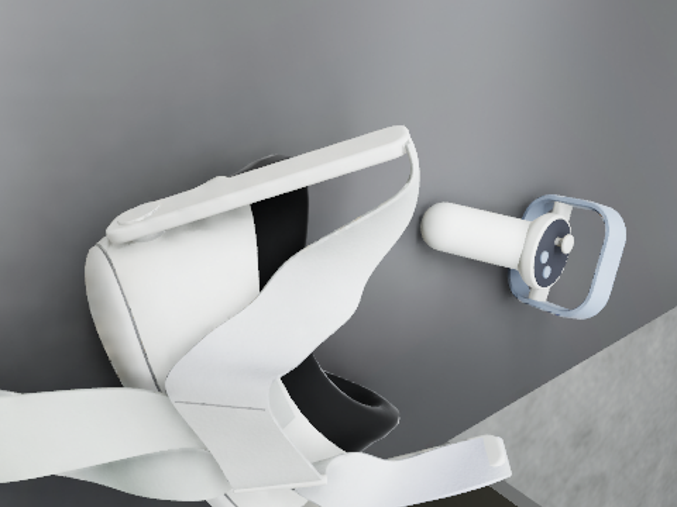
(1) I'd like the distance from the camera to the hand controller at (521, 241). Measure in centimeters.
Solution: 43.2 cm
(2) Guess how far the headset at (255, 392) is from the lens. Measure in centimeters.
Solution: 26.2 cm
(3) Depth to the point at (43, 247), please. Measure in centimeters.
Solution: 31.1 cm
